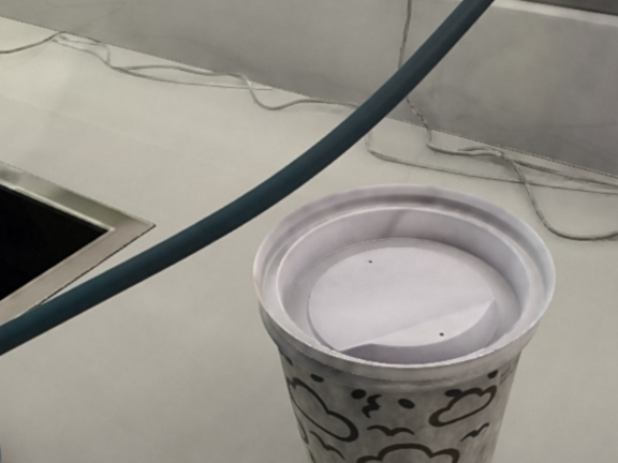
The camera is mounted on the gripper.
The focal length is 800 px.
Q1. Tell me the distance between the camera and the patterned paper cup at column 380, row 435. Use inches. A rough figure will do. Digits only.
A1. 9

Q2. Give an estimate of the distance between the patterned paper cup at column 380, row 435 and the white lid at column 340, row 259. Use inches. A rough figure will do. Digits only.
A2. 3

Q3. From the camera, how far is the white lid at column 340, row 259 in inches? A rough figure will do. Digits only.
A3. 11

Q4. Now determine: the surface at column 58, row 318 or the surface at column 400, row 368, which is farther from the camera?
A4. surface at column 58, row 318

Q5. Which is more close to camera, the surface at column 336, row 202 or the surface at column 553, row 284?
A5. surface at column 553, row 284

Q6. Compute the norm of the vector from the surface at column 400, row 368 to the surface at column 58, row 318. Use inches. A rough figure will do. Digits only.
A6. 4

